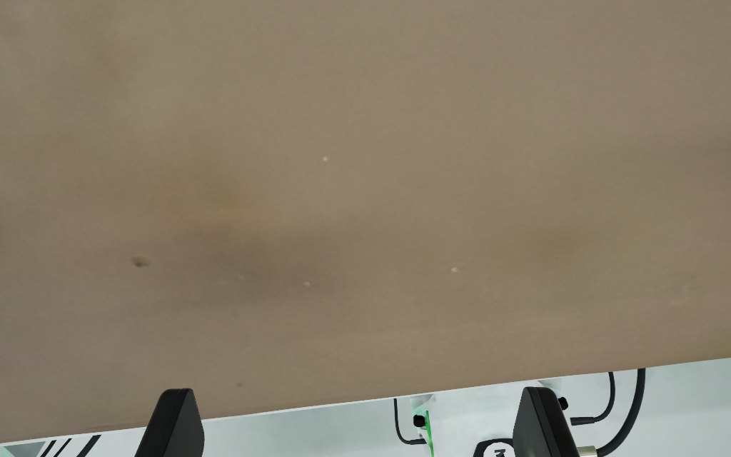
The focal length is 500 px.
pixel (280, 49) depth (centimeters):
30.4
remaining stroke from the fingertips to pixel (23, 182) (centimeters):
23.3
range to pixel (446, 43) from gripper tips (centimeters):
23.2
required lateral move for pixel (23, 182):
left
